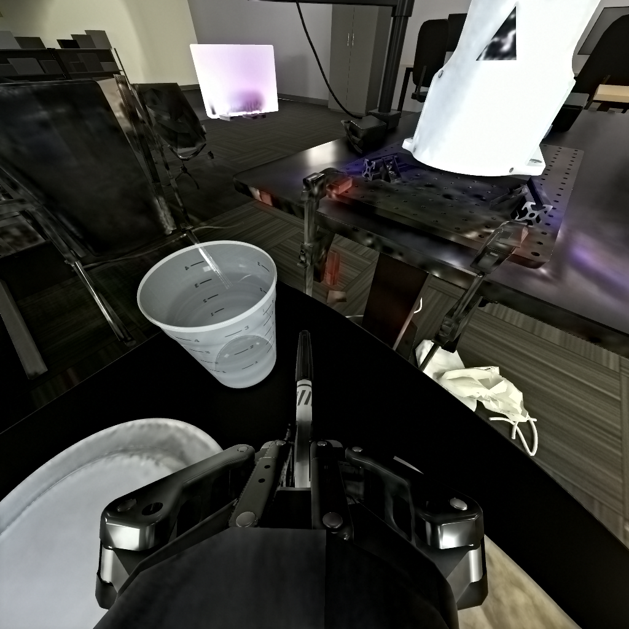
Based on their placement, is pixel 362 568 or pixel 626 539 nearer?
pixel 362 568

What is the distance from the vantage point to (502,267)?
0.23 m

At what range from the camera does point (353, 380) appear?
0.775 ft

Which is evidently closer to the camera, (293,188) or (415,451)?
(415,451)

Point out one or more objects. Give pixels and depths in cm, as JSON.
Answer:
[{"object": "clear plastic cup", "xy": [241, 354], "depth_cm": 17.5}]

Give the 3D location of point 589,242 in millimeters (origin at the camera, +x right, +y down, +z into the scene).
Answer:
(311, -82, 264)

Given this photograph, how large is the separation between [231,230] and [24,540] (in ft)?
5.99

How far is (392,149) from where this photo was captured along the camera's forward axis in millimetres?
454

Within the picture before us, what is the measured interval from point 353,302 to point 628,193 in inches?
37.84

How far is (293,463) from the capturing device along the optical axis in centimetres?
13.0

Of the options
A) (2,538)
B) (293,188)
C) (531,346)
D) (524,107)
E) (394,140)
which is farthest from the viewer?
(531,346)

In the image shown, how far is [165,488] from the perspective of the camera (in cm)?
8.8

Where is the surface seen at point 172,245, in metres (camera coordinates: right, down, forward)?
(-0.982, -0.477, 1.611)

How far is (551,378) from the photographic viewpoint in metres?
0.99

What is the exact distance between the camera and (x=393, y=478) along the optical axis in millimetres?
97

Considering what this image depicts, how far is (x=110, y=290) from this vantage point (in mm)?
1312

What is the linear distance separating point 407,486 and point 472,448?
0.15 meters

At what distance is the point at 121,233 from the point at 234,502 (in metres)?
1.79
